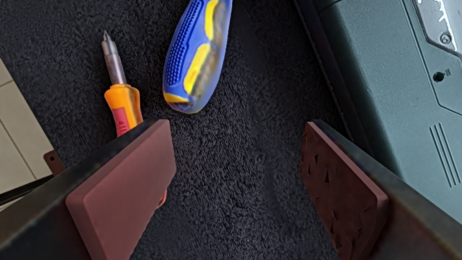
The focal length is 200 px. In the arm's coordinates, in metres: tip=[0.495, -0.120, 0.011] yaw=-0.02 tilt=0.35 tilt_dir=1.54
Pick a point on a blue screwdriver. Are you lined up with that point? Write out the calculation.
Blue screwdriver: at (192, 46)
Spot straight below the gripper: (238, 138)
Gap right in the image ≈ -0.024 m
Gap up in the image ≈ 0.050 m
Image right, in the arm's axes = (cos(yaw), sin(yaw)) = (cos(-0.02), sin(-0.02)) = (1.000, -0.020)
Image up, in the arm's axes = (-sin(yaw), cos(yaw)) = (0.020, 1.000)
Move = gap right · image right + gap up · image up = -0.024 · (1.000, -0.020) + 0.050 · (0.020, 1.000) = (-0.023, 0.050) m
New position = tip + move = (0.495, -0.120) + (-0.023, 0.050) = (0.472, -0.070) m
Length of the move = √((-0.023)² + 0.050²) = 0.055 m
Lined up (within 0.02 m)? 0.055 ≥ 0.02, so no
